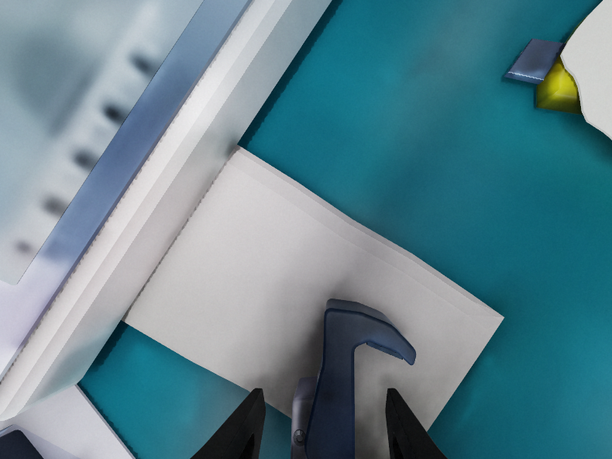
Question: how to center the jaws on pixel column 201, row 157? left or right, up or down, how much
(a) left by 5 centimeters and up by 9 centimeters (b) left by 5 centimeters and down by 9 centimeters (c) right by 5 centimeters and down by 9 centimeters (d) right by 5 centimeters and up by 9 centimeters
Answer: a

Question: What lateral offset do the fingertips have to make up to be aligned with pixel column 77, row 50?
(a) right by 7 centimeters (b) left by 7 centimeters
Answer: b

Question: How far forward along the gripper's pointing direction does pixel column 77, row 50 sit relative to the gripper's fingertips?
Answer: 2 centimeters

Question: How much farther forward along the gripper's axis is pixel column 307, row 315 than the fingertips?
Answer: 2 centimeters

